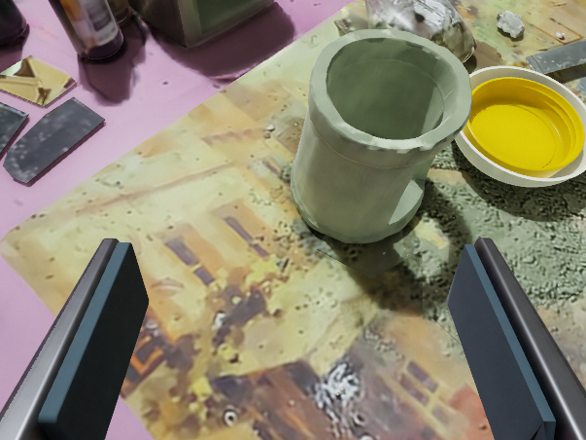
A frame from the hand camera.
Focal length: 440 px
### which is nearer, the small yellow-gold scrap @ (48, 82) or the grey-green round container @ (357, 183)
the grey-green round container

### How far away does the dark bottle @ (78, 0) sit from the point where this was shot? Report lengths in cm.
~24.4 cm

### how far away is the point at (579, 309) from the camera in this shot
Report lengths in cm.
~22.5 cm

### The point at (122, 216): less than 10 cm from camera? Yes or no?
no

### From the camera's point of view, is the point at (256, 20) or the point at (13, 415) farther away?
the point at (256, 20)

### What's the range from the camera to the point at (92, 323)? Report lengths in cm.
~8.5 cm

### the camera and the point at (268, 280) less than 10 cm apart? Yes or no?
no

